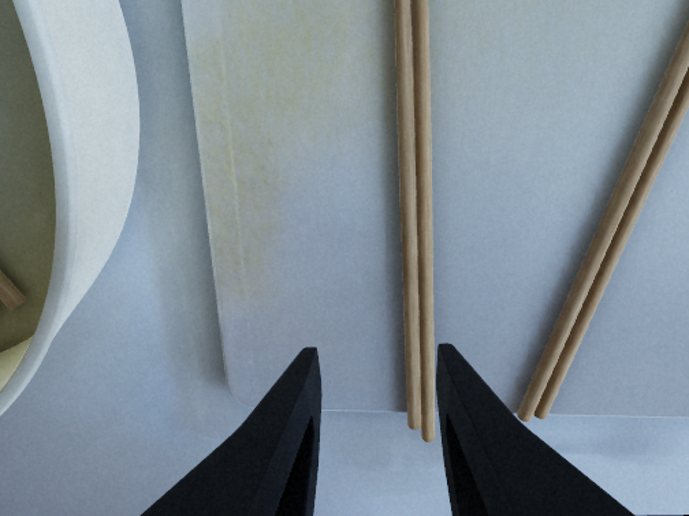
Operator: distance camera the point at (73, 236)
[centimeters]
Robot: 13.2 cm
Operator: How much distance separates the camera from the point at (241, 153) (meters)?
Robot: 0.188 m
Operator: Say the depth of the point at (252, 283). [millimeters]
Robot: 211 mm
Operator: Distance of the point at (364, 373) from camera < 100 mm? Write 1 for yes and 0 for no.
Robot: 0
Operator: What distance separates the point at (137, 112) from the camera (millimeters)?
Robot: 179 mm
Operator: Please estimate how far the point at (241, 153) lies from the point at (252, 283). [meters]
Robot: 0.058 m
